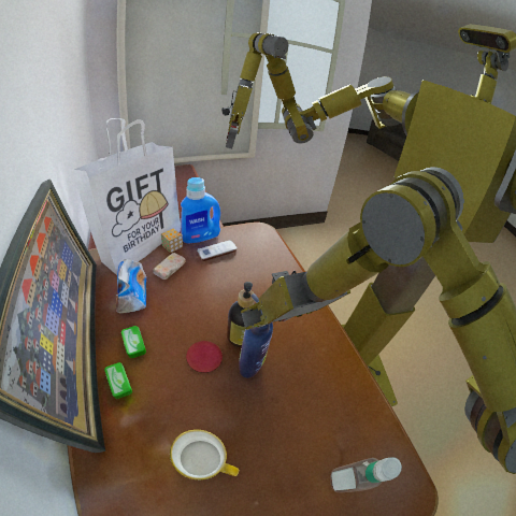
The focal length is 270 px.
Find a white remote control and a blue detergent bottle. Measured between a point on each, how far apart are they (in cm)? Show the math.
White remote control: at (216, 251), depth ≈ 94.0 cm
Blue detergent bottle: at (197, 210), depth ≈ 90.1 cm
Difference across the image ≈ 15.1 cm
Depth difference = 94.0 − 90.1 = 3.9 cm
Straight-line distance = √(difference across the image² + depth difference²) = √(15.1² + 3.9²) = 15.6 cm
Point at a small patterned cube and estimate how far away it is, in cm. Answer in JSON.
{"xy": [175, 238], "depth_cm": 91.9}
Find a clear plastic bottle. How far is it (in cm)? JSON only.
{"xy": [357, 481], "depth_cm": 33.1}
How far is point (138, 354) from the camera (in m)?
0.62
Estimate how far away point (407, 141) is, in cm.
57.9
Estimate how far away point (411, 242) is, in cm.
17.2
